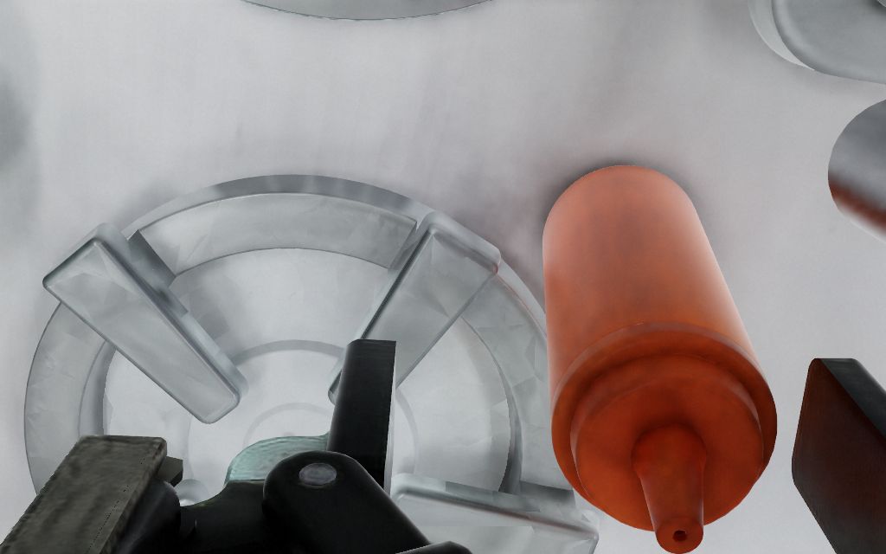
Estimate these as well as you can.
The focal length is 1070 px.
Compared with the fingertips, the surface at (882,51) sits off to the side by 7 centimetres to the right.
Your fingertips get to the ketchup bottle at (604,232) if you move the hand 1 centimetre to the right, 1 centimetre up and 4 centimetres forward.
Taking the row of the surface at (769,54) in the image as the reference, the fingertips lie below it.
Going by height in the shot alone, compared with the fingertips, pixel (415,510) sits lower.
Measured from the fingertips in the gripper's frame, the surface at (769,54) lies 5 centimetres to the right, 4 centimetres up and 8 centimetres forward.
